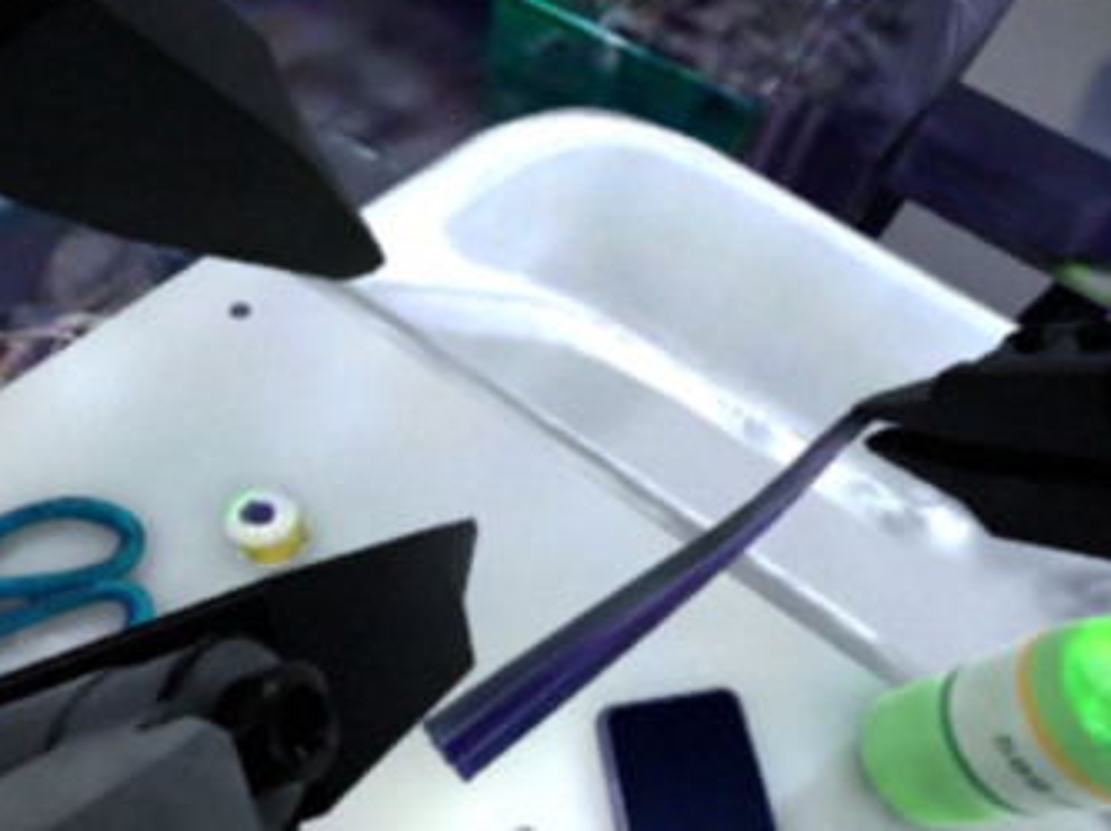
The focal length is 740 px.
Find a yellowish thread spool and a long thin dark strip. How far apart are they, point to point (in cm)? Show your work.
Yellowish thread spool: pixel (258, 512), depth: about 39.3 cm
Long thin dark strip: pixel (502, 699), depth: about 11.4 cm
Difference across the image: about 15.0 cm
Depth difference = 39.3 - 11.4 = 27.9 cm
Total distance = sqrt(difference across the image^2 + depth difference^2) = sqrt(15.0^2 + 27.9^2) = 31.7 cm
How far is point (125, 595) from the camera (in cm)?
37.7
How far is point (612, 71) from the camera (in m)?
1.41
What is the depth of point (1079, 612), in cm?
71.2
